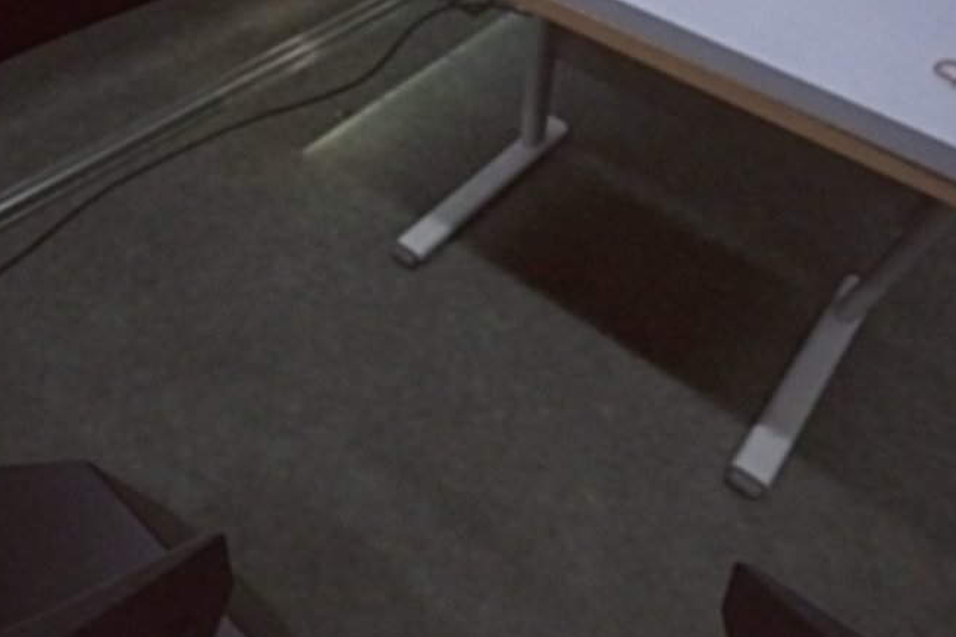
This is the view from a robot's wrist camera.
The along-axis distance from the fingertips to pixel 911,137 works out to 34.0 centimetres.
Pixel 911,137 is positioned to the gripper's right.
The up/down offset of pixel 911,137 from the tool axis, in the gripper's frame, is 6.8 centimetres up.
